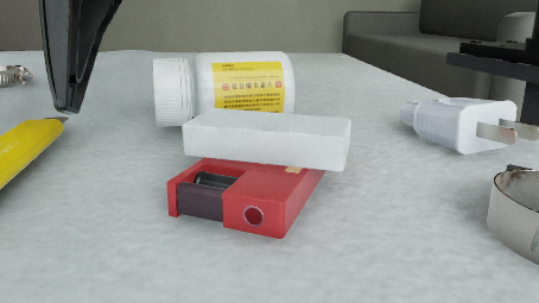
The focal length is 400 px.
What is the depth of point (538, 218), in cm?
9.1
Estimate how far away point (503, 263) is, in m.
0.094
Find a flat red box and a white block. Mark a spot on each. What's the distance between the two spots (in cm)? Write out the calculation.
Flat red box: at (202, 194), depth ≈ 10.6 cm
White block: at (279, 132), depth ≈ 11.9 cm
Offset in the image plane ≈ 2.6 cm
Depth offset = 11.9 − 10.6 = 1.3 cm
Total distance = √(offset in the image plane² + depth offset²) = √(2.6² + 1.3²) = 2.9 cm
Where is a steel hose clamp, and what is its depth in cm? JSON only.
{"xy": [8, 71], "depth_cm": 29.1}
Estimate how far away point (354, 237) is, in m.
0.104
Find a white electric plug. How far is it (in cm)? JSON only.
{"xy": [486, 121], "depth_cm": 16.4}
